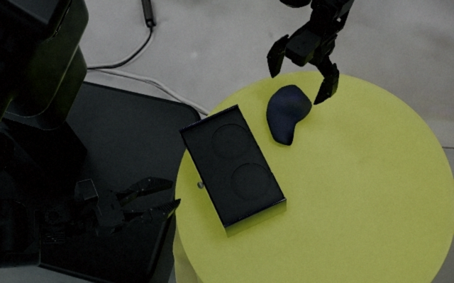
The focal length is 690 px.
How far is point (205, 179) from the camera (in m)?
1.465
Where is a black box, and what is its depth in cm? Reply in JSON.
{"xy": [249, 178], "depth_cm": 146.0}
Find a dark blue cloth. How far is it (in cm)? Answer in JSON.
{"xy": [294, 100], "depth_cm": 153.5}
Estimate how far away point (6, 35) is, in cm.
108.1
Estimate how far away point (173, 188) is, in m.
1.953
